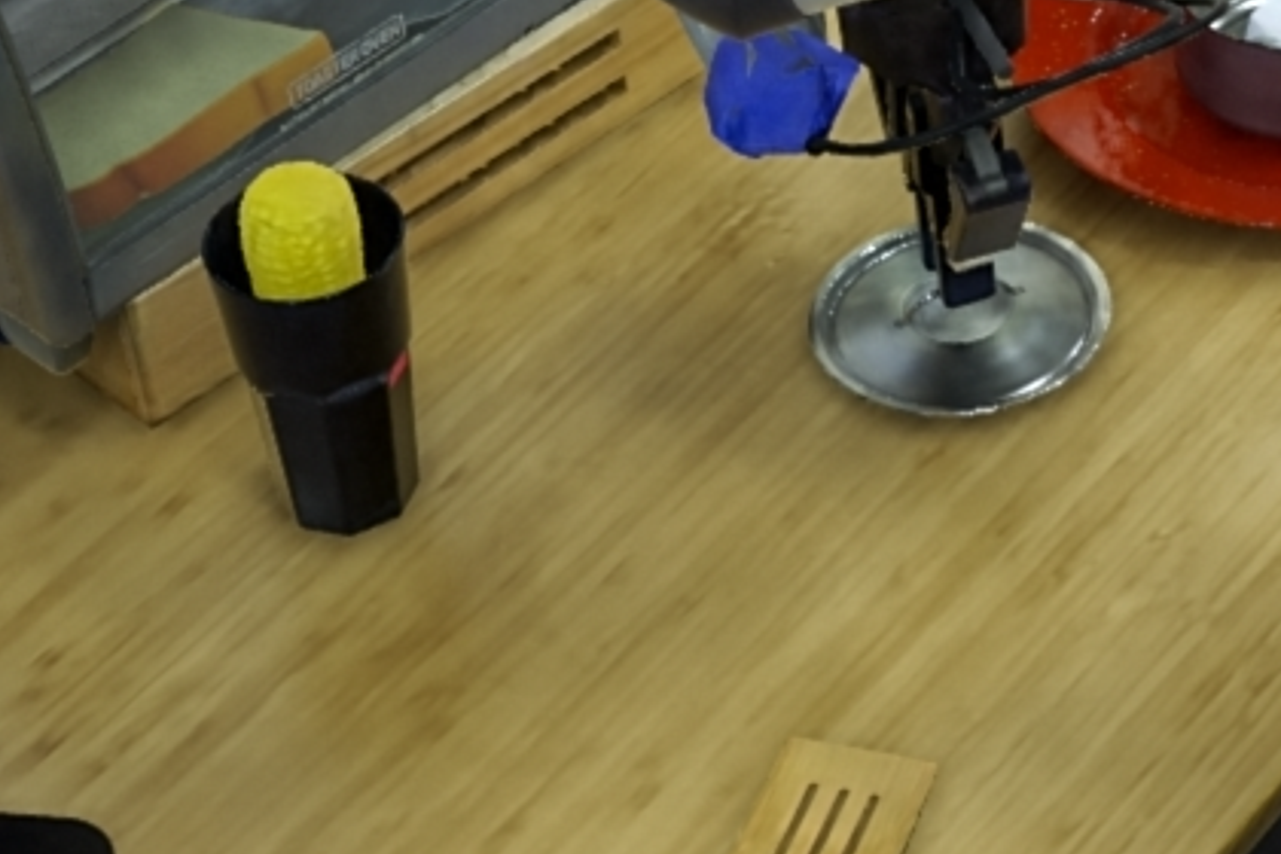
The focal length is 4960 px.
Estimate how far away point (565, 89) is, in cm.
206.4
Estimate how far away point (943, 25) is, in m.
1.846
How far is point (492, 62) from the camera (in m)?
2.032
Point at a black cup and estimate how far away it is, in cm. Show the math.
Pixel: (321, 352)
Edge pixels: (241, 374), (411, 340)
Apparent size = √((411 - 241)² + (374 - 340)²) = 173 px
Physical size ≈ 6.5 cm
Distance = focal length · physical size / apparent size = 4960 · 6.5 / 173 = 186.4 cm
